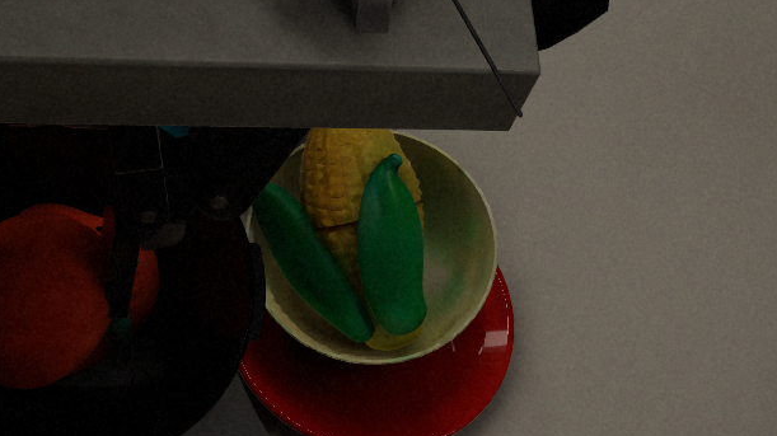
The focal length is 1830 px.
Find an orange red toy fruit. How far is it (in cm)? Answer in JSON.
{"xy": [8, 296], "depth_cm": 47.6}
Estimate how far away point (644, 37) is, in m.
0.700
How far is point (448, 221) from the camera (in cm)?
61.2
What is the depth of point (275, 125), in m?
0.330
